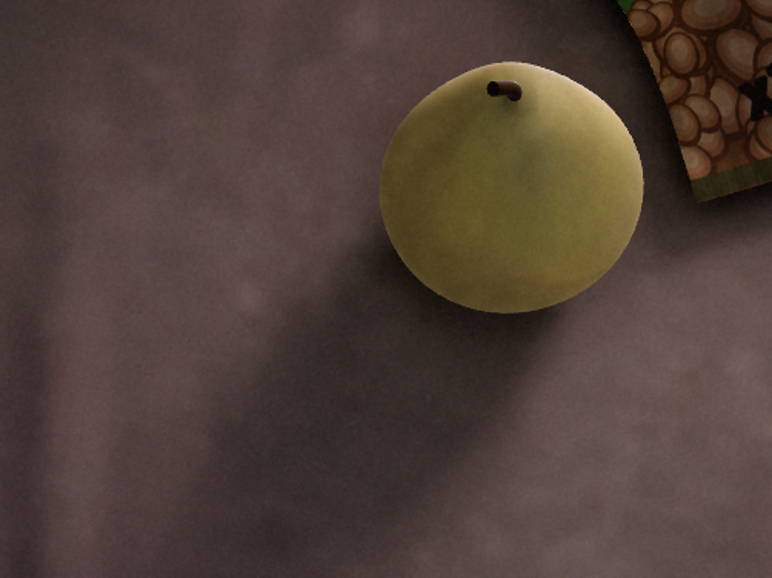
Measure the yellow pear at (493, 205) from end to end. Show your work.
Actual size ≈ 7.2 cm
Edges: (419, 280), (601, 99)
Size in pixels = √((601 − 419)² + (280 − 99)²) = 257 px
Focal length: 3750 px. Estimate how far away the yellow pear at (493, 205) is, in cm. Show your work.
Distance = focal length × actual size / size in pixels = 3750 × 7.2 / 257 = 105.1 cm
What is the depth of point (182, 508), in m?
1.04
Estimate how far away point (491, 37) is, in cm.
112.1
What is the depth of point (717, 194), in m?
1.09
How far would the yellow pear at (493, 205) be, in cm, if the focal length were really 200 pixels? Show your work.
Distance = focal length × actual size / size in pixels = 200 × 7.2 / 257 = 5.6 cm
